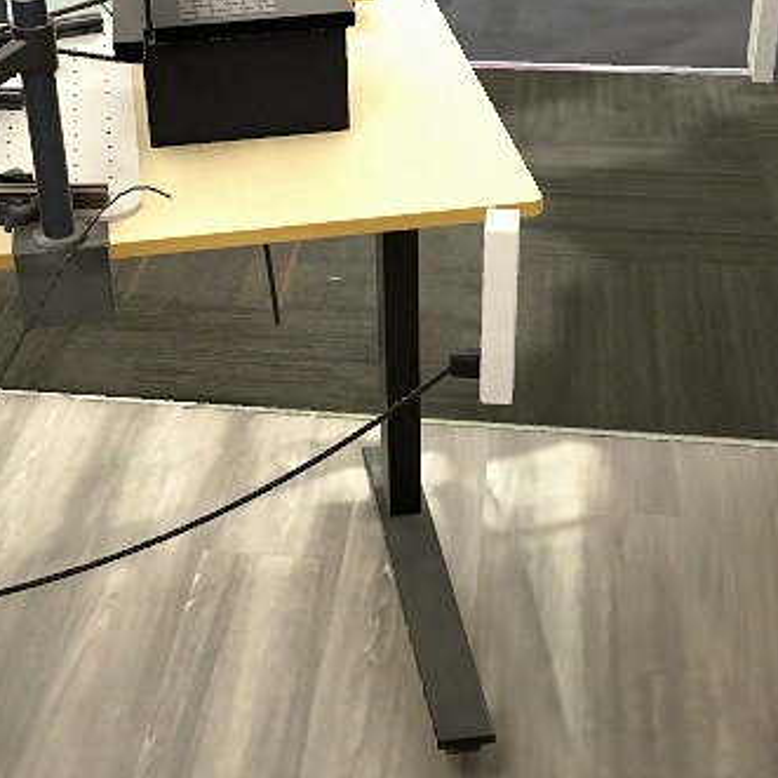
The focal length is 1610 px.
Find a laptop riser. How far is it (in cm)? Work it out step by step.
Position in the image: (238, 88)
Edge pixels: (145, 97), (347, 78)
Apparent span = sqrt((347 - 145)^2 + (97 - 78)^2) = 203 px
True span: about 23.8 cm
Depth = focal length * true span / apparent span = 1610 * 23.8 / 203 = 188.8 cm
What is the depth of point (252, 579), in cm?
256.5
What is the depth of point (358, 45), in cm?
216.4
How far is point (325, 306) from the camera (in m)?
3.283
